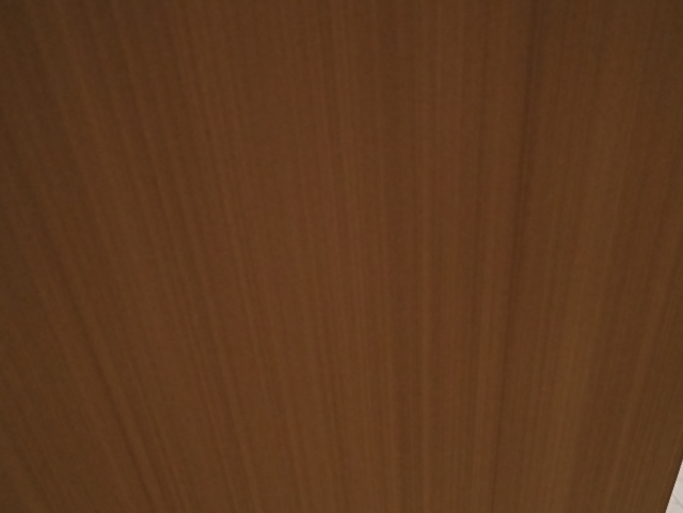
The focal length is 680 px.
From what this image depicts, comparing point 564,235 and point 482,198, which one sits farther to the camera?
point 564,235

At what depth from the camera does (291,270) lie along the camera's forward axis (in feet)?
1.05

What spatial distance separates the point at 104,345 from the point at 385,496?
0.21m

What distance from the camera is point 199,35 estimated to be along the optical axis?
252mm

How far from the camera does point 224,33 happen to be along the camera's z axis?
254mm

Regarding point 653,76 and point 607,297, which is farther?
point 607,297

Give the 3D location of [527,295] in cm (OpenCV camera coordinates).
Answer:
(9.9, 2.1, 36.5)

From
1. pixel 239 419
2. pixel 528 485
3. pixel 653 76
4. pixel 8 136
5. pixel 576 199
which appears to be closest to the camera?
pixel 8 136

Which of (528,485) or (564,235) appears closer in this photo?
(564,235)

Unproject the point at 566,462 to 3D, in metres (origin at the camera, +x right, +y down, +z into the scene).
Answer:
(0.150, 0.137, 0.459)

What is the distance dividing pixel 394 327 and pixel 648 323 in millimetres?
158

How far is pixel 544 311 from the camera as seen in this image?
375mm

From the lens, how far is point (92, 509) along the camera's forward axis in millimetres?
377

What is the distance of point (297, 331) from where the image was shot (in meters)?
0.34

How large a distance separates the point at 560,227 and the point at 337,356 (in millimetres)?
131

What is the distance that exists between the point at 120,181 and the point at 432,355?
0.19 m

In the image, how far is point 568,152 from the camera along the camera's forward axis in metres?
0.32

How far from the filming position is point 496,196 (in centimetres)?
32.4

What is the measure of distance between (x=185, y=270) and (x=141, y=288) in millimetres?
21

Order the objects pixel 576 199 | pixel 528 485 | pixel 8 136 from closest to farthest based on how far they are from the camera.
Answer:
pixel 8 136
pixel 576 199
pixel 528 485

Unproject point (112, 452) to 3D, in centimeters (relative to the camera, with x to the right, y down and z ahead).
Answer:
(-12.0, 10.3, 35.7)

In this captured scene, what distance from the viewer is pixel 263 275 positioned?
1.041 feet

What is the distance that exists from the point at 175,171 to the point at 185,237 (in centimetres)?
3.2
